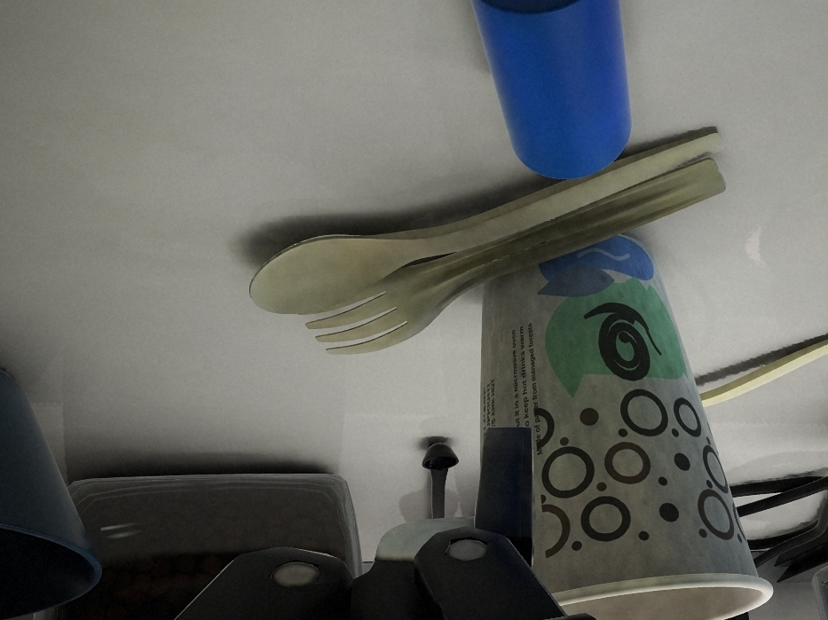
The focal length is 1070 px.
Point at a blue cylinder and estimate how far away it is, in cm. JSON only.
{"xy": [541, 53], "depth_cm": 21.1}
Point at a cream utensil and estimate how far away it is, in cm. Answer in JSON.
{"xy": [784, 367], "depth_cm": 44.6}
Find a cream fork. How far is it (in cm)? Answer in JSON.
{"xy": [414, 294], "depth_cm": 34.1}
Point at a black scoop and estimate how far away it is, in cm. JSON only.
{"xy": [444, 457], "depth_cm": 50.4}
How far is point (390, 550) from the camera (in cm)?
13.1
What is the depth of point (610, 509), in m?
0.288
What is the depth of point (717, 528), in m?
0.295
